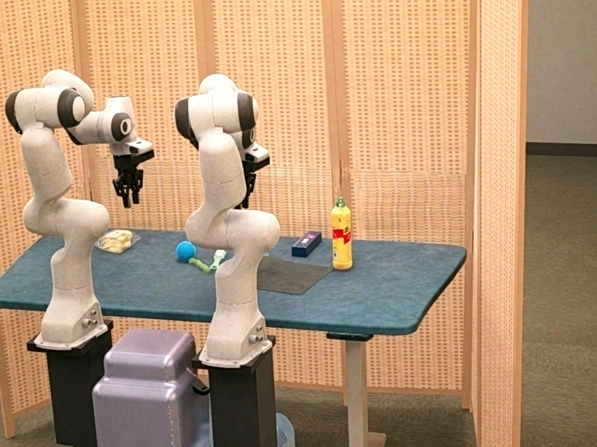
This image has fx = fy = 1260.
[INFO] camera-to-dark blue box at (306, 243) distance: 4.2 m.
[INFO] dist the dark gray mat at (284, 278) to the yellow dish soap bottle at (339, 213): 0.3 m.
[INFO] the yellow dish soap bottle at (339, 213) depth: 4.0 m.
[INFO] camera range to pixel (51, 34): 4.4 m.
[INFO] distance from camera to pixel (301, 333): 4.7 m.
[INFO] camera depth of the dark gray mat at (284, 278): 4.0 m.
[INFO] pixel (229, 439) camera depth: 3.5 m.
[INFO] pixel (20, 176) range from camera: 4.4 m.
